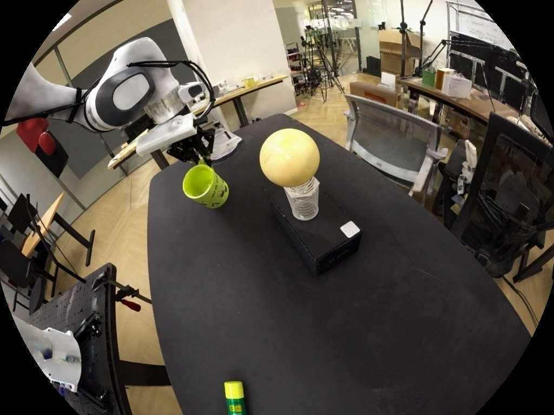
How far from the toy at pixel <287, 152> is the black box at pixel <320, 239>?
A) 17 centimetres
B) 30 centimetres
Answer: A)
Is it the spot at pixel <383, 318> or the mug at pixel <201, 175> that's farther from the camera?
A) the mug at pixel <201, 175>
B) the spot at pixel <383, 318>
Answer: A)
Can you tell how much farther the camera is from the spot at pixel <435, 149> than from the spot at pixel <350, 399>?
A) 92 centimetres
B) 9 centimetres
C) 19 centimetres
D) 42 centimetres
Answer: D)
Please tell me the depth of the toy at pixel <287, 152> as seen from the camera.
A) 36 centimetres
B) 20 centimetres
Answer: B)
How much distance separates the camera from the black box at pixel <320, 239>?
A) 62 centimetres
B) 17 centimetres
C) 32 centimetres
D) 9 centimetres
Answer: C)
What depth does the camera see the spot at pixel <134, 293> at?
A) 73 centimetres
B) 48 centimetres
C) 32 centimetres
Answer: B)
